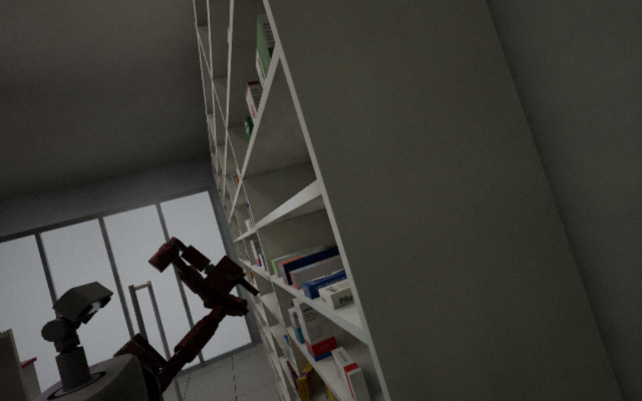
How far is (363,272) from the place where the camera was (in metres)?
0.29

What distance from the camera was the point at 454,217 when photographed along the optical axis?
1.056 feet

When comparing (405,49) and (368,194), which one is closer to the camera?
(368,194)

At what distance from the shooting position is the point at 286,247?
36.35 inches

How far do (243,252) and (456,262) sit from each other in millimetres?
1943

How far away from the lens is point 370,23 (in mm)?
325

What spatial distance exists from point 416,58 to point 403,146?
0.307 ft

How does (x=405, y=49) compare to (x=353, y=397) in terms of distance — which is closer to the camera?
(x=405, y=49)

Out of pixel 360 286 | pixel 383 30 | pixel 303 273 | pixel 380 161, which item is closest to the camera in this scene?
pixel 360 286

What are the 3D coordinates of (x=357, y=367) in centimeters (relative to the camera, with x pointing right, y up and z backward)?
(5.0, -22.8, -46.1)

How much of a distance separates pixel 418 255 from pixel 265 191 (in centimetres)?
67.1

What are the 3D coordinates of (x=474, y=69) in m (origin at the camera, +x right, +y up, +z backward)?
(0.161, 0.137, -0.353)

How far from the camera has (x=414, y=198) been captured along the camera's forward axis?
0.31 meters

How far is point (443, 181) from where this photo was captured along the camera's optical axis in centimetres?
32.4

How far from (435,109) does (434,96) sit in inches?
0.53

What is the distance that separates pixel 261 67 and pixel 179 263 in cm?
82.1

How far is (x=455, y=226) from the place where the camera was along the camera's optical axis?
0.32 metres

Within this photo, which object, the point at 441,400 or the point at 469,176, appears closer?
the point at 441,400

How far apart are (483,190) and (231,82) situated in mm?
521

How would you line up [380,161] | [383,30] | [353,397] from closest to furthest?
[380,161] → [383,30] → [353,397]

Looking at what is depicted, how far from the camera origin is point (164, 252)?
102.5cm

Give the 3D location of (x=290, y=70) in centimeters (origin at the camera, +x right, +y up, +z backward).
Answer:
(-2.7, 11.4, -29.5)

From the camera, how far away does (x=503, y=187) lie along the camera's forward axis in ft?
1.12
